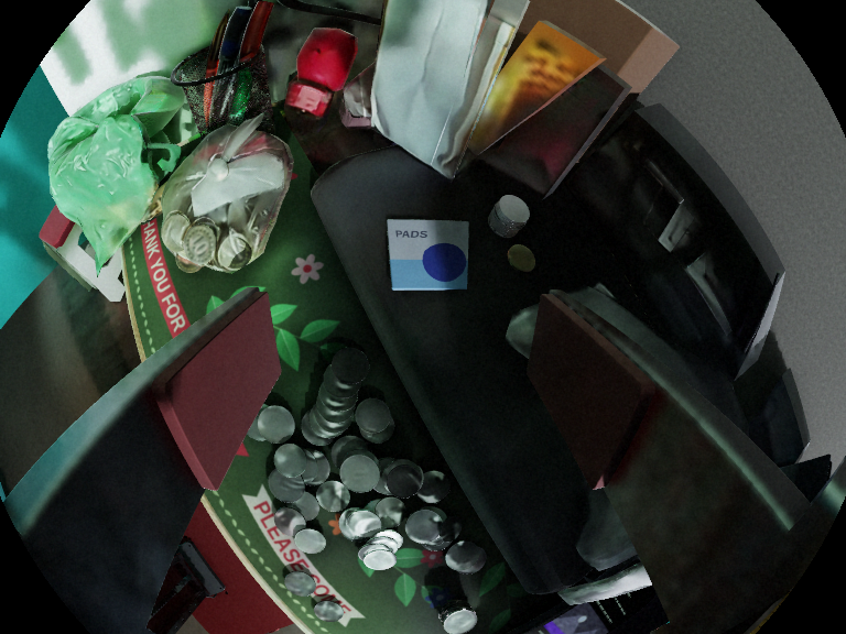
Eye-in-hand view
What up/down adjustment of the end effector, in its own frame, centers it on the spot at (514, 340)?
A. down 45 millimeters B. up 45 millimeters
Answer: A
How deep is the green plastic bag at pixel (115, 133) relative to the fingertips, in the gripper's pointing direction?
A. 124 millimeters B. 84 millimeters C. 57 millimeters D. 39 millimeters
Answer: B
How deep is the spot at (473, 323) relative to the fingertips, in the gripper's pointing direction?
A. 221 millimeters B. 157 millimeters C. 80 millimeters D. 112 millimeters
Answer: D
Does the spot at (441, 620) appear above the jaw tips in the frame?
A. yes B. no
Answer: B
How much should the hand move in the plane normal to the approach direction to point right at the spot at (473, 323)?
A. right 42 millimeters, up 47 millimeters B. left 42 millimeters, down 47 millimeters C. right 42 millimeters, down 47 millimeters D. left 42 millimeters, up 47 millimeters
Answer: C
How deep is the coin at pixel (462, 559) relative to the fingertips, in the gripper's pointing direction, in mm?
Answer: 24 millimeters
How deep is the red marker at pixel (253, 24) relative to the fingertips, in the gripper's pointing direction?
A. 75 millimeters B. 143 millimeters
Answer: B
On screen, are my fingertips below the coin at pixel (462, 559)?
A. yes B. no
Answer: B
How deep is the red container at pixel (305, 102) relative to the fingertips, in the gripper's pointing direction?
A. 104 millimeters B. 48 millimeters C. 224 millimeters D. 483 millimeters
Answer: C
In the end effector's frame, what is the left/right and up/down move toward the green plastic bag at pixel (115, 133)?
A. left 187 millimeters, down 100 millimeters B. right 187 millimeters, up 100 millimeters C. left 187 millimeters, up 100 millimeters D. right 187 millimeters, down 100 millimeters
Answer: C
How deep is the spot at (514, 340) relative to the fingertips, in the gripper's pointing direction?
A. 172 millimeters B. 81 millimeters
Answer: B
